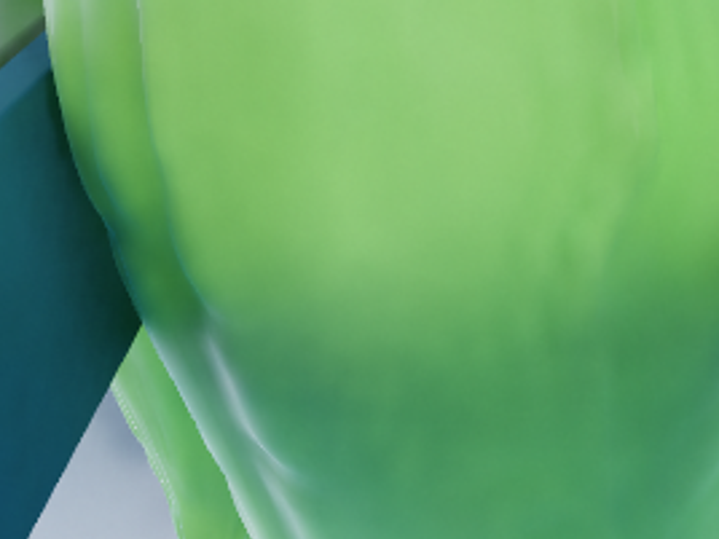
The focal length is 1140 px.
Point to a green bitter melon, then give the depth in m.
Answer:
(529, 242), 0.052 m

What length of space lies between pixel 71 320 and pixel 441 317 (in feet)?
0.09

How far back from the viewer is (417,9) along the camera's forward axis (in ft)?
0.15

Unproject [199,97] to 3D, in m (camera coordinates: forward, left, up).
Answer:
(0.052, 0.007, 0.008)

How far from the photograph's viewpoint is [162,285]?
65 millimetres

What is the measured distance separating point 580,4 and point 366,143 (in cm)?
1.1

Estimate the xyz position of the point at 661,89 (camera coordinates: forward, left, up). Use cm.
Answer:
(5.0, -1.3, 0.8)

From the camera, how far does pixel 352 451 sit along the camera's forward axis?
6.4 centimetres

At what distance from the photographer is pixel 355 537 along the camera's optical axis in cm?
7.1

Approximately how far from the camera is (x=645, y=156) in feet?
0.16

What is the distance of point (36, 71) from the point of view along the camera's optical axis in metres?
0.07

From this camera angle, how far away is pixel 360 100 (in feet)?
0.16

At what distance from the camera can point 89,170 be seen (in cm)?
6.6
